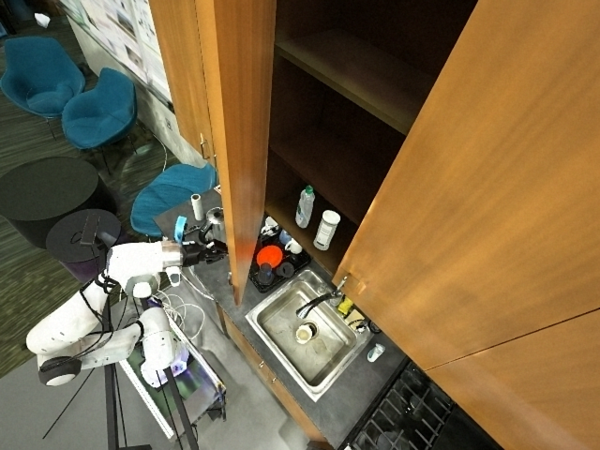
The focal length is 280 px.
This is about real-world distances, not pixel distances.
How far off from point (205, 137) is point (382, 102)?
936 mm

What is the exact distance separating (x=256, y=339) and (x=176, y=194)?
1.639 m

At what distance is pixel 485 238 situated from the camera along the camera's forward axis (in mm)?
586

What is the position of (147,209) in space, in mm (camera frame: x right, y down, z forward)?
(-1295, -131, 2408)

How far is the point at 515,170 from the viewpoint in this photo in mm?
484

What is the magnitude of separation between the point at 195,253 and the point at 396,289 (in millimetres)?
618

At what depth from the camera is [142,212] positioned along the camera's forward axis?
7.796 ft

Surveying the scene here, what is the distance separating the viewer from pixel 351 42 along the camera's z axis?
83.2cm

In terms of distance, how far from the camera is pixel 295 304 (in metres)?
1.741

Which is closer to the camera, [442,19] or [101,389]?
[442,19]

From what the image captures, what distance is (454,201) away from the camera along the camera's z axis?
1.946 feet

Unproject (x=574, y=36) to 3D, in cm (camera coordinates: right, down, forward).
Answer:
(34.9, -24.0, 36.1)

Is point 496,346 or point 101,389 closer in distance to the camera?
point 496,346

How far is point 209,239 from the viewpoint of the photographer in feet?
5.554

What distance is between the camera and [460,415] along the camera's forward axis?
4.274ft

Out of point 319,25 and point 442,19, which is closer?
point 442,19

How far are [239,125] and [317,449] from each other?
186.4cm
